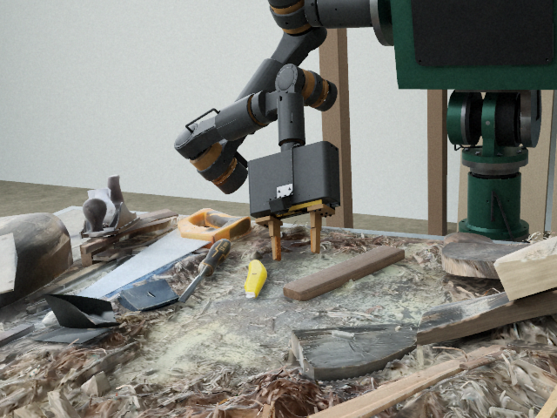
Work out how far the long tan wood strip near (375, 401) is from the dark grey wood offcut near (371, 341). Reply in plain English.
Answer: distance from the long tan wood strip near (375, 401) to the dark grey wood offcut near (371, 341) is roughly 0.7 ft
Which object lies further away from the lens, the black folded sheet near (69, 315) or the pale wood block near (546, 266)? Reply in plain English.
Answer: Ranking the black folded sheet near (69, 315) and the pale wood block near (546, 266) by depth, the farther comes out as the black folded sheet.
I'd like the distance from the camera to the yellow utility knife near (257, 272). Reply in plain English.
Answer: The depth of the yellow utility knife near (257, 272) is 4.1 ft.
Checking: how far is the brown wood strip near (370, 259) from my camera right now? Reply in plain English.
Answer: As far as I can tell, the brown wood strip near (370, 259) is 4.2 ft from the camera.
